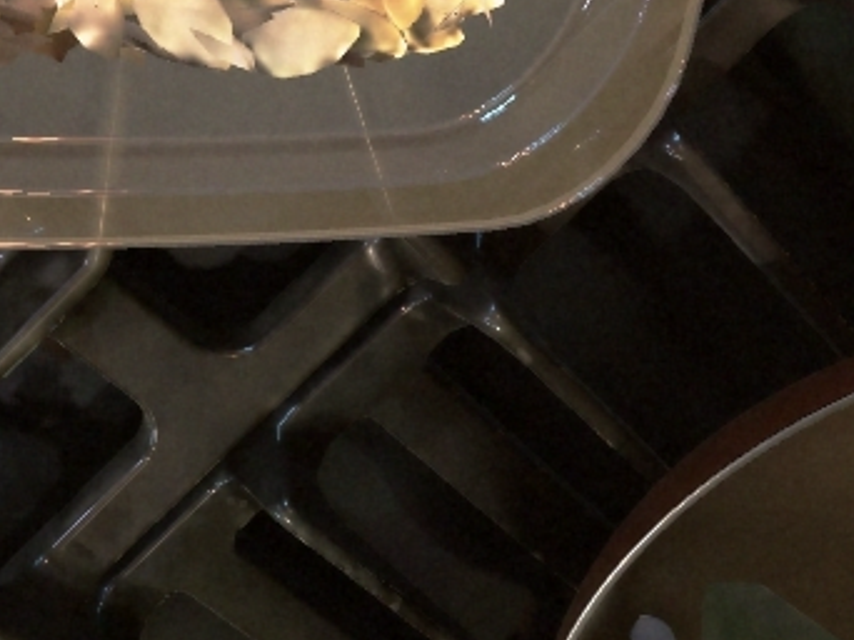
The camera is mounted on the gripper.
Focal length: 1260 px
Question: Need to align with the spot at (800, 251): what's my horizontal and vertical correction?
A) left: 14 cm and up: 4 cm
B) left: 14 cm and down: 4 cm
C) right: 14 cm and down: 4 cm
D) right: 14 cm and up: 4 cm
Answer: D)

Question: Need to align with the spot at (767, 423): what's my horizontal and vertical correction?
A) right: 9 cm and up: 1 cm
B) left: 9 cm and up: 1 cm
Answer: A)

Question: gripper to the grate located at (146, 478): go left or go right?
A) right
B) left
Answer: B)

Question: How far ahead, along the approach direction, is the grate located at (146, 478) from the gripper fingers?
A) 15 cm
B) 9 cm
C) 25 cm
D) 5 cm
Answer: A)

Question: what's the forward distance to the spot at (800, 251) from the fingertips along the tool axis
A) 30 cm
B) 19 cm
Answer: B)

